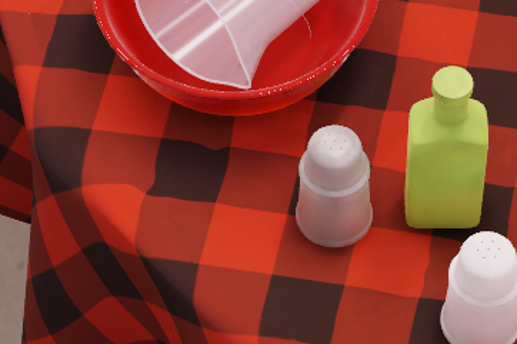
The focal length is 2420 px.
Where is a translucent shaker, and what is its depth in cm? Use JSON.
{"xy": [342, 187], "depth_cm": 130.2}
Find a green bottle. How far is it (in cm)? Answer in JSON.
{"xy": [446, 159], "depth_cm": 128.7}
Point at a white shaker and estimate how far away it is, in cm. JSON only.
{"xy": [493, 290], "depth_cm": 125.1}
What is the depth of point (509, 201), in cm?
135.2
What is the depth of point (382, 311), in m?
1.315
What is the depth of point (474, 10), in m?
1.432
